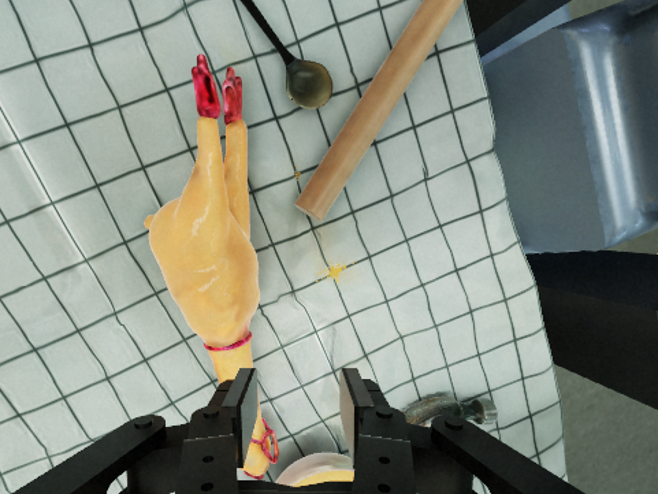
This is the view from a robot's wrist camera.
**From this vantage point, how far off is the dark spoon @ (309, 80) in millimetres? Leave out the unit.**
306

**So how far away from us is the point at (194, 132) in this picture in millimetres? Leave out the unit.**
285

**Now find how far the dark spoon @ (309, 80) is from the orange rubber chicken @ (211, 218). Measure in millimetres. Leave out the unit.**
151

